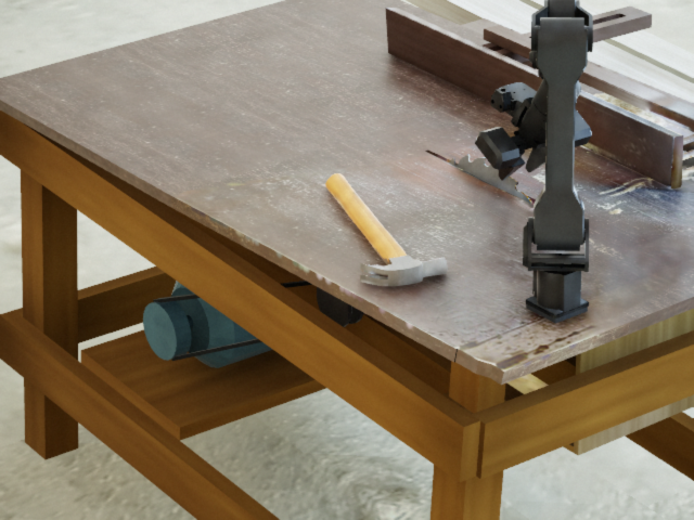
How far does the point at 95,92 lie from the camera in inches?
171.67

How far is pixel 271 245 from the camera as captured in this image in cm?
380.5

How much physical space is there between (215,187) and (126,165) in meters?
0.171

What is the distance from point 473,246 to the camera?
12.438 feet

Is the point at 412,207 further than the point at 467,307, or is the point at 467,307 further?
the point at 412,207

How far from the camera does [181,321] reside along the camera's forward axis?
4303 mm

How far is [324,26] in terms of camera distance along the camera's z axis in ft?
15.187

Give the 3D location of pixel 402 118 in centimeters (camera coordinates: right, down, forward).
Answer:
(9.1, -23.1, 423.6)

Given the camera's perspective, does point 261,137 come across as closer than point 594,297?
No

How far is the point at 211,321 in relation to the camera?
4.317 m

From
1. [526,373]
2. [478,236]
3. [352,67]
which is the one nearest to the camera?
[526,373]

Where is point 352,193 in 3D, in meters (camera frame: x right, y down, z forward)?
(0.009, -0.100, 3.911)

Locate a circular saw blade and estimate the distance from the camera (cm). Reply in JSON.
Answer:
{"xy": [482, 170], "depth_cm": 400.8}

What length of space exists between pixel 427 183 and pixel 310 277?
13.70 inches

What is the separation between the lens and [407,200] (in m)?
3.941

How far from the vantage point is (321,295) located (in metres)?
3.905

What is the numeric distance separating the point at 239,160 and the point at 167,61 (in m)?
0.461

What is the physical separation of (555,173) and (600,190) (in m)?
0.445
